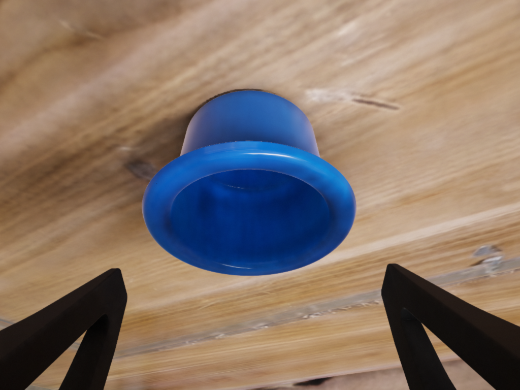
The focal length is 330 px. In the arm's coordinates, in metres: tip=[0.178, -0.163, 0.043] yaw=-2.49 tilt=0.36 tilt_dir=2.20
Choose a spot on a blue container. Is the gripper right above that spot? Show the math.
Blue container: at (260, 207)
Where the gripper would land: (254, 156)
Error right in the picture ≈ 0.003 m
Error up in the picture ≈ -0.022 m
Picture right, in the arm's axes = (cos(yaw), sin(yaw)) = (cos(-2.49), sin(-2.49)) = (-0.795, -0.606)
Picture up, in the arm's axes = (-sin(yaw), cos(yaw)) = (0.606, -0.795)
Move = error right × picture right + error up × picture up = 0.003 × (-0.795, -0.606) + (-0.022) × (0.606, -0.795) = (-0.016, 0.016) m
Target = tip + move = (0.178, -0.163) + (-0.016, 0.016) = (0.162, -0.147) m
Length of the move = √((-0.016)² + 0.016²) = 0.023 m
Lined up (within 0.02 m)? 0.023 ≥ 0.02, so no
